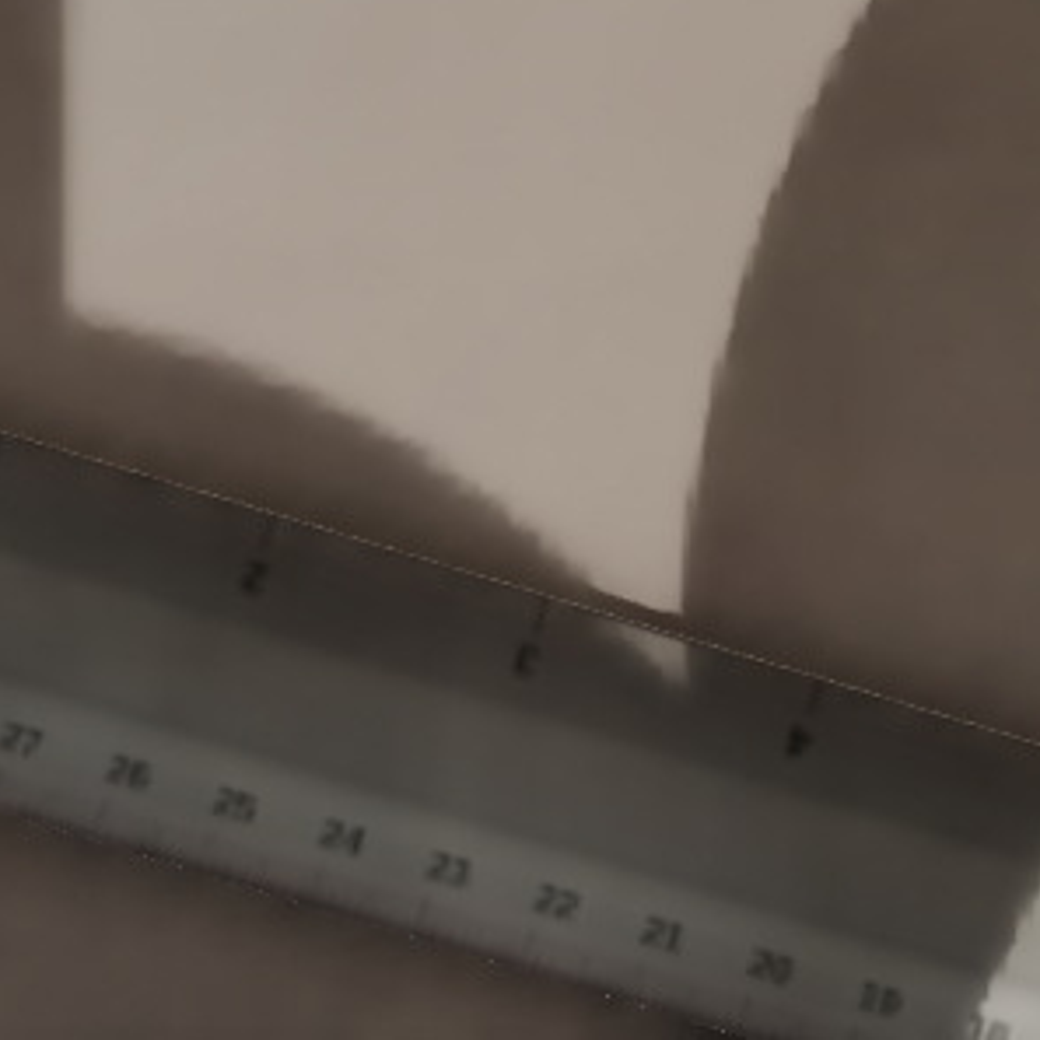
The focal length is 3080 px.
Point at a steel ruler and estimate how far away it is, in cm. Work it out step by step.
Position in the image: (505, 817)
Opposite edges: (491, 962), (597, 609)
Size in pixels = sqrt((597 - 491)**2 + (962 - 609)**2) = 369 px
Real size ~ 3.3 cm
Distance = focal length * real size / size in pixels = 3080 * 3.3 / 369 = 27.5 cm
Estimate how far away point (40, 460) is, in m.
0.276
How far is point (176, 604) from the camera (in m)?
0.276
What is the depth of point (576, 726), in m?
0.275
